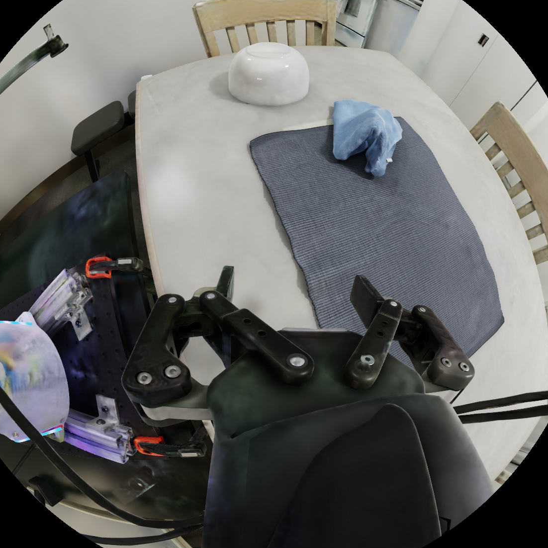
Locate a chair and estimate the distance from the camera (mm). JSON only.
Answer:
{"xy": [475, 132], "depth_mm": 348}

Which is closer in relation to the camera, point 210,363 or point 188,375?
point 188,375

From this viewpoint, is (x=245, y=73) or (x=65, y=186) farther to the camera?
(x=65, y=186)

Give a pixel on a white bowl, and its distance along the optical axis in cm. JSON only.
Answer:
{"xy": [262, 69], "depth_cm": 24.4}

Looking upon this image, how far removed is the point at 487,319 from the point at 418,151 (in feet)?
1.026

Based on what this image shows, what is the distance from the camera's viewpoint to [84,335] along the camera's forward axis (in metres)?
0.227

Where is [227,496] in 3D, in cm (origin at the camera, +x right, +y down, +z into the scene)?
(-0.8, 4.4, 2.8)

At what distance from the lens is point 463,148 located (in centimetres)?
32.8

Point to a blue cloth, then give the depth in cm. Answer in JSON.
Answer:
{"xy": [376, 130], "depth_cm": 21.9}

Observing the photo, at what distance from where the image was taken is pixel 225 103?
12.03 inches

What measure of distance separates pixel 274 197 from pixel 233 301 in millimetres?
131

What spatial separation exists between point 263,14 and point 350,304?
2.436 feet

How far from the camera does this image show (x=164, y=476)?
21.2 centimetres

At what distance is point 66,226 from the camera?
0.275 metres

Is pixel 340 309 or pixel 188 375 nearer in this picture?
pixel 188 375

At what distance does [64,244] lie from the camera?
0.881 ft

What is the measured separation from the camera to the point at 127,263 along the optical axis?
22.6 centimetres

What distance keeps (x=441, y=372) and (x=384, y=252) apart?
8.40 inches

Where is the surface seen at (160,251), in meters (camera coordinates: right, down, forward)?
(-0.138, -0.026, 0.250)

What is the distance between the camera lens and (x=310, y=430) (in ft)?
0.112
